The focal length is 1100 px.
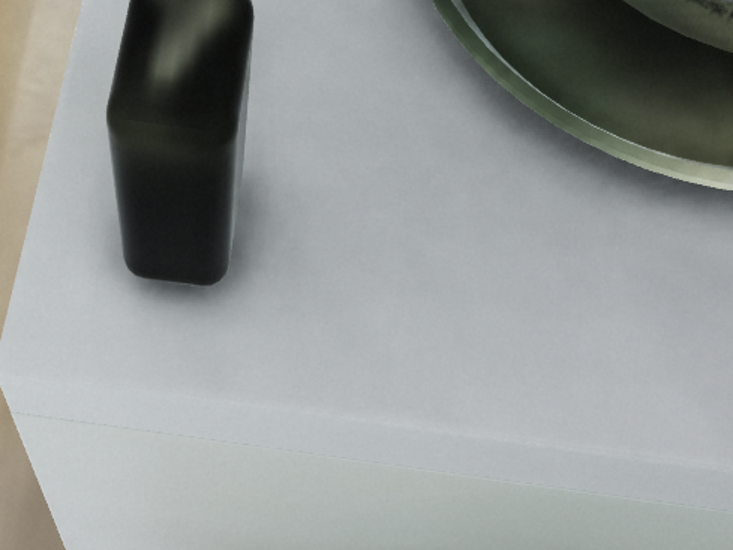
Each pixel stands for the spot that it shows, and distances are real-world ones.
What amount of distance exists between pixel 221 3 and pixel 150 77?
0.023 meters

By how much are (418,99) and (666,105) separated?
66 mm

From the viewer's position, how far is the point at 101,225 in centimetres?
27.2

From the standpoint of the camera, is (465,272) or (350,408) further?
(465,272)

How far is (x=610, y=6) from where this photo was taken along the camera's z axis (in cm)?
32.3

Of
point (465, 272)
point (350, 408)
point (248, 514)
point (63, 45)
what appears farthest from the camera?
point (63, 45)

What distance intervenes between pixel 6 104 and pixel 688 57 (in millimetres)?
799

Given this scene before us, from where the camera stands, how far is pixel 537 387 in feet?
0.892

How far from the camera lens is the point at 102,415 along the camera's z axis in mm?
274

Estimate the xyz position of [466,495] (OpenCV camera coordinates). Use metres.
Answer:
(0.027, 0.060, 0.307)

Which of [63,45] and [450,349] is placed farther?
[63,45]

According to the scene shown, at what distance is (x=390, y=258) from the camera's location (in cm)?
28.1

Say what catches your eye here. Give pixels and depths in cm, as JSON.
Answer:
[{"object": "black box", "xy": [174, 225], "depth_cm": 23.8}]

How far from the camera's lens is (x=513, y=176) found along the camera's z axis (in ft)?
0.977

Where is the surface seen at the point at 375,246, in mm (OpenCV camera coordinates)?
(2, -7, 282)

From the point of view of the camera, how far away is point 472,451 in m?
0.274

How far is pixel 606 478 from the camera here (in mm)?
283
